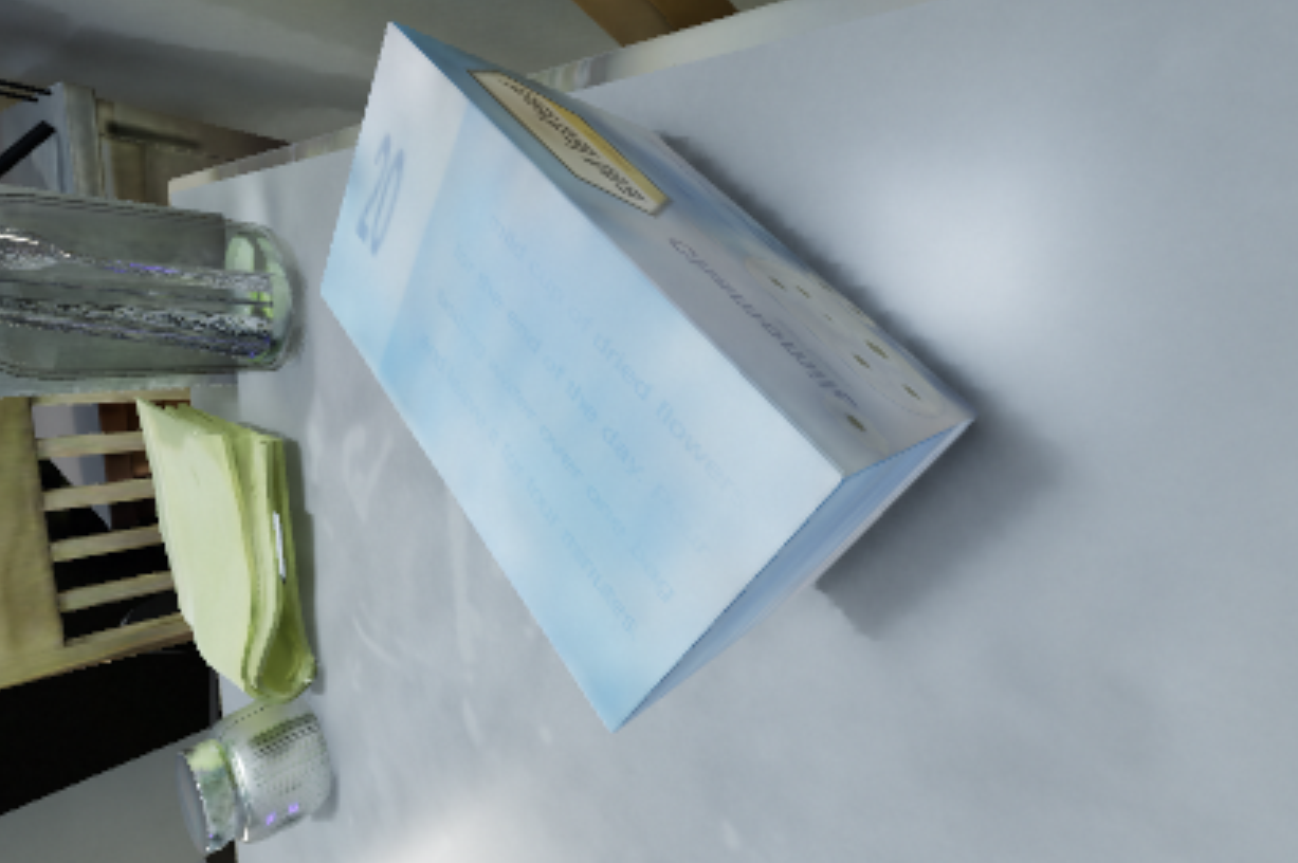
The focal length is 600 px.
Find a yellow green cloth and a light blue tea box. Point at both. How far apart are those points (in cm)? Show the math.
Yellow green cloth: at (236, 518), depth ≈ 35.9 cm
Light blue tea box: at (610, 318), depth ≈ 9.3 cm
Offset across the image ≈ 28.2 cm
Depth offset = 35.9 - 9.3 = 26.6 cm
Straight-line distance = sqrt(offset across the image^2 + depth offset^2) = sqrt(28.2^2 + 26.6^2) = 38.8 cm
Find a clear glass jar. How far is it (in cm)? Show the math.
Location: (134, 315)
Opposite edges: (96, 203), (96, 377)
Apparent size = 377 - 203 = 174 px
Actual size ≈ 8.0 cm
Depth = focal length * actual size / apparent size = 600 * 8.0 / 174 = 27.6 cm
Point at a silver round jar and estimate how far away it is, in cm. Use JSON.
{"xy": [280, 750], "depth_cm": 36.8}
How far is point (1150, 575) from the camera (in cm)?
12.4
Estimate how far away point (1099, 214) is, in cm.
12.2
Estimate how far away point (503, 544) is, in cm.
11.6
